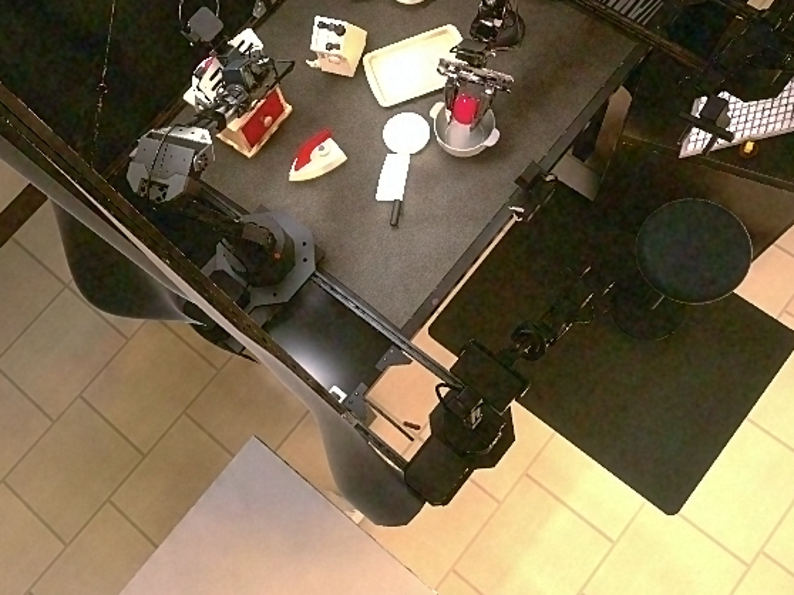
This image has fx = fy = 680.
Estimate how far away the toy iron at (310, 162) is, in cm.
144.5
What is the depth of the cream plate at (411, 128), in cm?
146.1
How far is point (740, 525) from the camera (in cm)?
189.8
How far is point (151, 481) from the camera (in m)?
2.098
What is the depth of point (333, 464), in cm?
98.4
